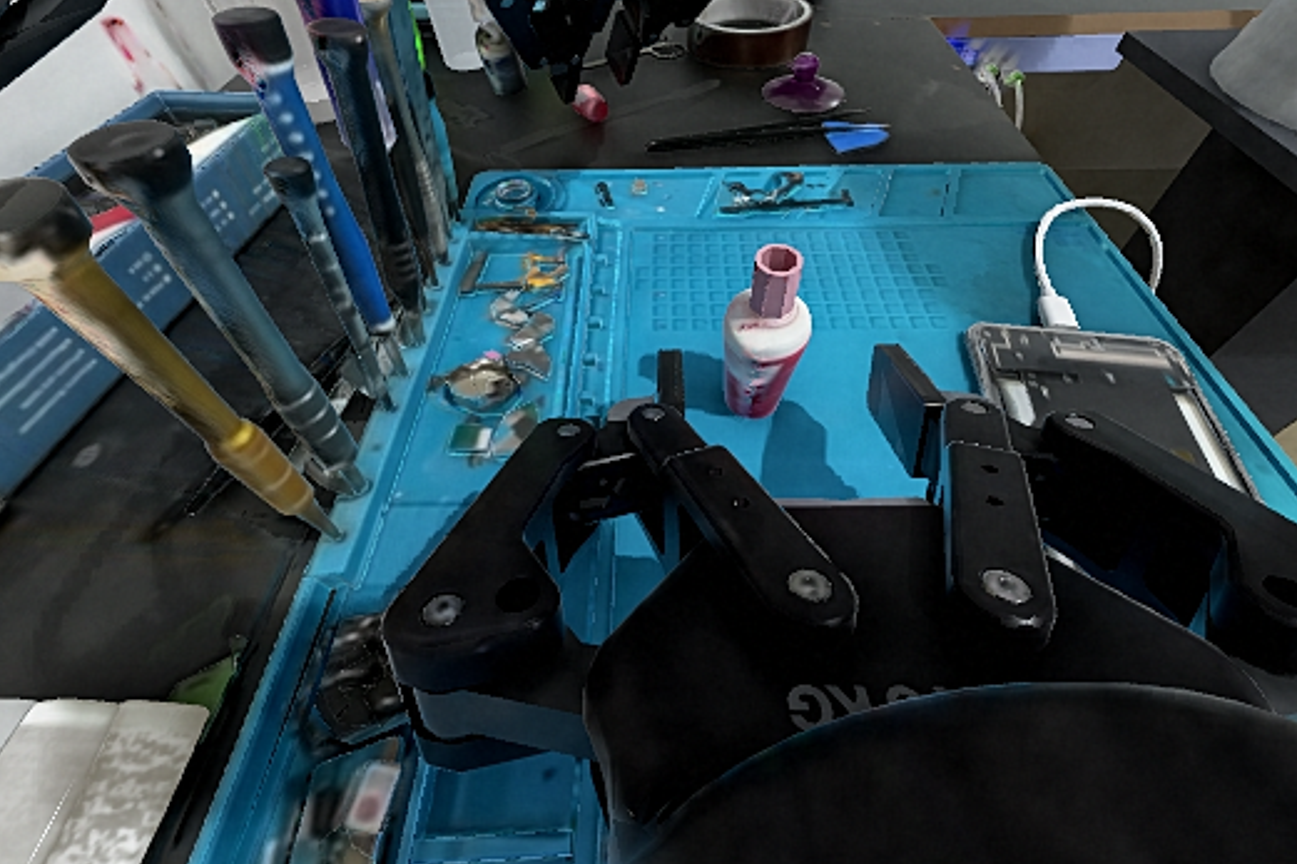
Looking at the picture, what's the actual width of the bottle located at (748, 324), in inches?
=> It's about 1.0 inches across.
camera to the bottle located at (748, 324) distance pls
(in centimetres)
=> Approximately 16.3 centimetres.
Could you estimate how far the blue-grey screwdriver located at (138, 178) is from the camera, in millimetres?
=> It's 91 millimetres away.
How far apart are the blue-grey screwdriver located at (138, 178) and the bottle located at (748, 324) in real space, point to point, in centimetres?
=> They're about 13.3 centimetres apart.
